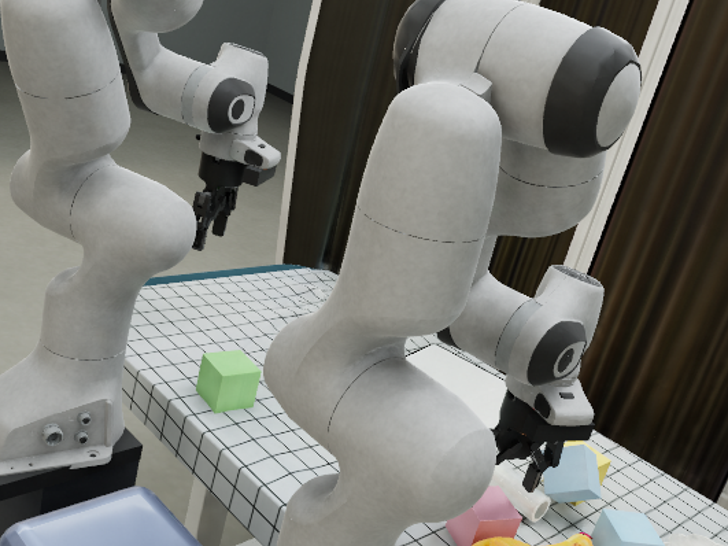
What's the actual width across the green foam cube at (228, 384)? [feet] Digits only.

0.4

Estimate the camera's range to the green foam cube at (228, 384). [feet] Digits only.

4.2

